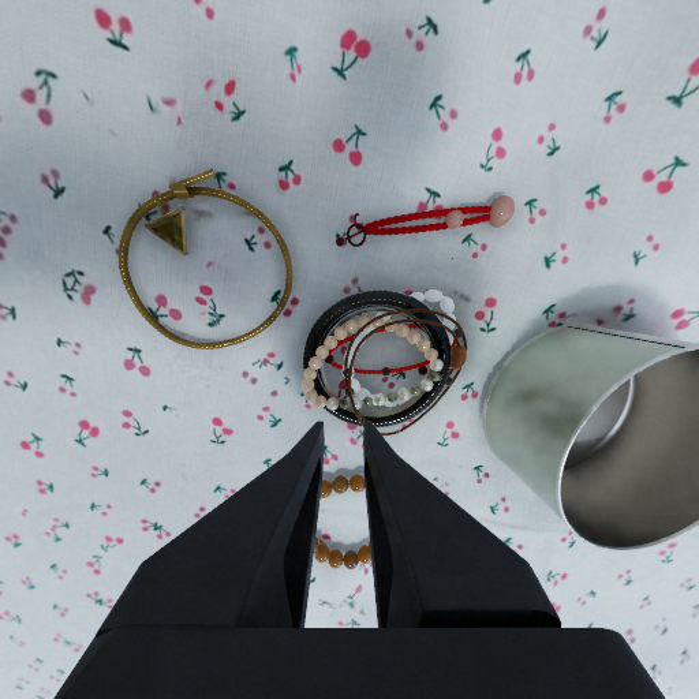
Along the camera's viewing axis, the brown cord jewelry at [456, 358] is 141 millimeters out.
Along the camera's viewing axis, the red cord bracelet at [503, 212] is 117 millimeters out.
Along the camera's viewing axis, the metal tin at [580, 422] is 98 millimeters out.
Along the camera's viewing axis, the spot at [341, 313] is 126 millimeters out.
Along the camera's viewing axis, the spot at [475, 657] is 31 millimeters out.
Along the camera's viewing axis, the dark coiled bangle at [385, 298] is 123 millimeters out.
